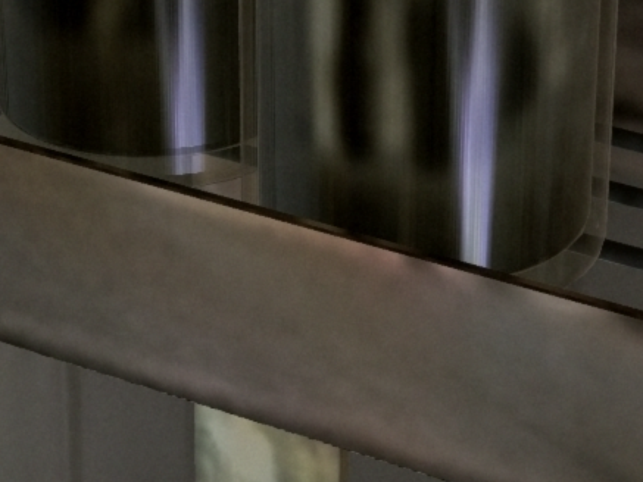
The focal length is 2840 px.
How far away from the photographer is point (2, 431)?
0.44m

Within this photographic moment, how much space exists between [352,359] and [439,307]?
1.3 centimetres

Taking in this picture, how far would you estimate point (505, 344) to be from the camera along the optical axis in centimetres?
27.8

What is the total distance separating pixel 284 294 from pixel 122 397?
0.446 ft

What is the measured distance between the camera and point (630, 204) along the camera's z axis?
0.33 metres

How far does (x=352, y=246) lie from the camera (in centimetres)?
28.4

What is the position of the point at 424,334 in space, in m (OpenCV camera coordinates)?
(0.010, 0.009, 0.283)

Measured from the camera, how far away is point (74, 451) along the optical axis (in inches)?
17.13

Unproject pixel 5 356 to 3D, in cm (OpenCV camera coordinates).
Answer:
(-4.8, 1.8, 43.3)

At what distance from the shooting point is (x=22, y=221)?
12.06 inches

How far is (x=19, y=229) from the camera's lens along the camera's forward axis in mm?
307

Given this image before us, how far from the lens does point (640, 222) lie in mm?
362

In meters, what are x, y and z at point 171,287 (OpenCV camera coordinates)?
(-0.016, 0.005, 0.299)

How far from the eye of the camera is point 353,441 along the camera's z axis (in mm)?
293
